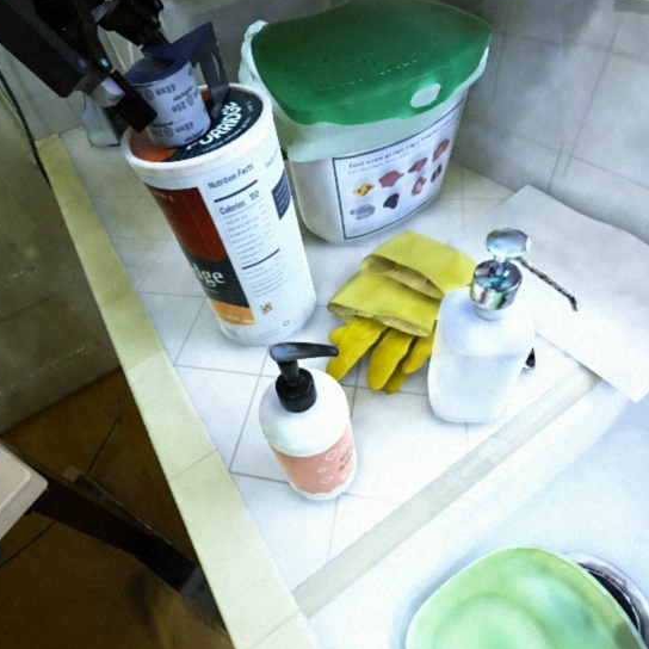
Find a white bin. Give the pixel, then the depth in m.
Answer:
[357,166], 0.479 m

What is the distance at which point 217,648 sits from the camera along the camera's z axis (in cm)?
107.0

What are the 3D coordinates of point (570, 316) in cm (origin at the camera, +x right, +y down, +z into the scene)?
(26.4, -0.9, 46.8)

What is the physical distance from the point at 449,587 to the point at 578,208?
465 mm

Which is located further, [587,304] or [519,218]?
[519,218]

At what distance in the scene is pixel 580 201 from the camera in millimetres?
535

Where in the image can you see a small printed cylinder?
(178, 119)

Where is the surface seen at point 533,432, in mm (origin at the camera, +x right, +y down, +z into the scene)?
(196, 101, 411)

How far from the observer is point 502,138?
580 millimetres

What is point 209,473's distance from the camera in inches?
15.93

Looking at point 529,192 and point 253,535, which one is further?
point 529,192

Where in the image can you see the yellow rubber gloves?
(403, 298)

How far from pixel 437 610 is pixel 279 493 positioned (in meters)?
0.214

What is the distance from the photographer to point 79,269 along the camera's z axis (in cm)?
118.1

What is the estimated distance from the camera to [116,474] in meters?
1.377

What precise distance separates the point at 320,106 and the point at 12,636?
1523 millimetres

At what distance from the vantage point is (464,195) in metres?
0.621

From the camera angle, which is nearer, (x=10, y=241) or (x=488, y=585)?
(x=488, y=585)

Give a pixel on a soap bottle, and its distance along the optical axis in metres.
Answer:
(320,458), 0.307 metres

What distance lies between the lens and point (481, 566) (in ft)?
1.463

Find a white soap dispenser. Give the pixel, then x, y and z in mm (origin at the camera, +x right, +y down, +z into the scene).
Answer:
(486, 379), at (127, 43, 342)

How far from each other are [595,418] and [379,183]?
352 mm
